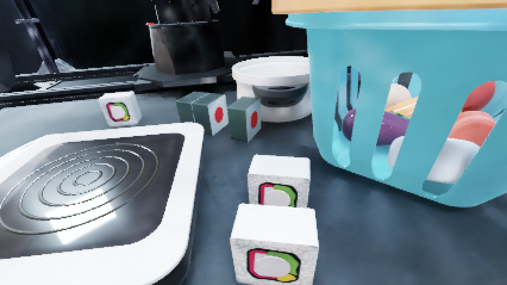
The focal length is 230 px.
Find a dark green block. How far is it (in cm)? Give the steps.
Position in the image: (244, 124)
Endpoints: (243, 96), (243, 141)
Size in pixels = 141 − 96 = 45 px
Actual size ≈ 4.9 cm
Distance = focal length × actual size / size in pixels = 230 × 4.9 / 45 = 25.0 cm
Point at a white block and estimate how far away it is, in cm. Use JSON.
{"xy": [113, 111], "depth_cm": 28.6}
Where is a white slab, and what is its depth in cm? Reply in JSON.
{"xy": [127, 221], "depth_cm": 11.5}
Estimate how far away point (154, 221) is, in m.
0.11
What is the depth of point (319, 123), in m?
0.17
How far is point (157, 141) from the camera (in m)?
0.18
